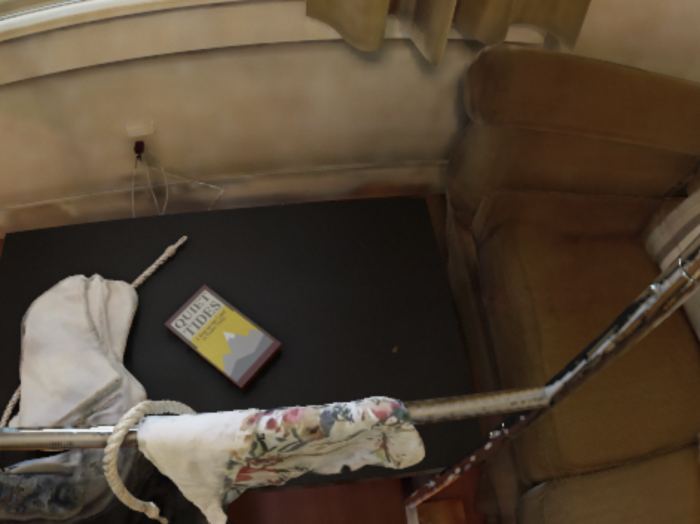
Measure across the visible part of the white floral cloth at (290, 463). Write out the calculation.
Physical size ≈ 24.6 cm
Endpoints: (166, 475), (424, 452)
Size in pixels = √((424 - 166)² + (475 - 452)²) = 259 px
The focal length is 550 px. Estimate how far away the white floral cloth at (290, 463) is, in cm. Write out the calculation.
Distance = focal length × physical size / size in pixels = 550 × 24.6 / 259 = 52.2 cm
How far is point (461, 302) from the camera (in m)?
1.35
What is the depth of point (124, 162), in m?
1.41
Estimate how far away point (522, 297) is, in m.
1.02
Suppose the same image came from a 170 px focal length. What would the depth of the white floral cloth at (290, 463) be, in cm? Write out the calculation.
Distance = focal length × physical size / size in pixels = 170 × 24.6 / 259 = 16.1 cm
